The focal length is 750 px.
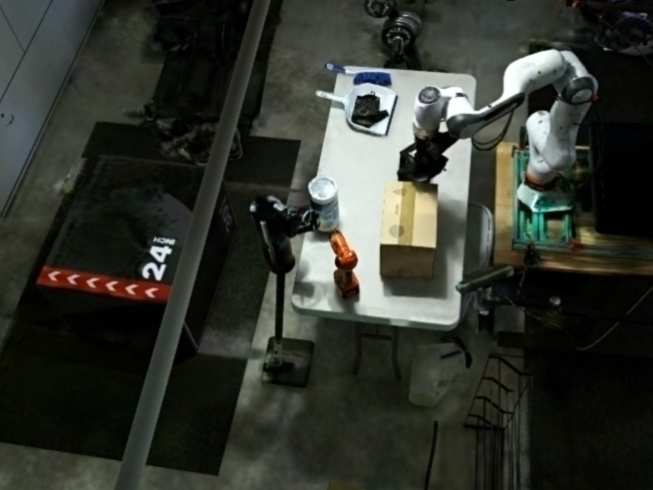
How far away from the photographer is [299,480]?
10.554 ft

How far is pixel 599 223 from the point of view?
284.5 cm

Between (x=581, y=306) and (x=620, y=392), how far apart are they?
0.437 meters

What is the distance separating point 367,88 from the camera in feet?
10.544

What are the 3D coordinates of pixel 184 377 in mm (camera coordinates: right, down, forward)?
(-664, 622, 3494)

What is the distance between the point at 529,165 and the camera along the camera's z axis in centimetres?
285.0

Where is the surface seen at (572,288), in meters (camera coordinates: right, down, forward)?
(1.187, 0.211, 3.628)

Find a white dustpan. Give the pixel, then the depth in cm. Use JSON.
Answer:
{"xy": [390, 98], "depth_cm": 319.7}

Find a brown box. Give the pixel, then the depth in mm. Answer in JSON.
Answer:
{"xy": [406, 202], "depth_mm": 2658}

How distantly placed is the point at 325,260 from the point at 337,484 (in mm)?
895

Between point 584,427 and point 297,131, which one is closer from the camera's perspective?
point 584,427

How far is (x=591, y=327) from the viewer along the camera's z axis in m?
3.316

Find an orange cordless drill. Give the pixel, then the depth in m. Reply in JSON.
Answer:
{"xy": [344, 257], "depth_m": 2.505}

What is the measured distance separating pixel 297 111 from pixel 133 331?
5.430 ft

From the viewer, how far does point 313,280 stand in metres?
2.755

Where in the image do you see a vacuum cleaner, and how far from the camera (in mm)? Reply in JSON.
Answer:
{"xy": [284, 355], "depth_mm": 3478}

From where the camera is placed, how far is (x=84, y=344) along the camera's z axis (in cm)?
361.7

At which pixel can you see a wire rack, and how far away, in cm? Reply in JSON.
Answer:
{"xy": [518, 372], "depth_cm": 272.7}

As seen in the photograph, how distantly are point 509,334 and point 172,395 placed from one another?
1578 millimetres

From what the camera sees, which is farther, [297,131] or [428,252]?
[297,131]

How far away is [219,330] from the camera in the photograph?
11.862 ft

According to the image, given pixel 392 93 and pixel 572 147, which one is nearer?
pixel 572 147
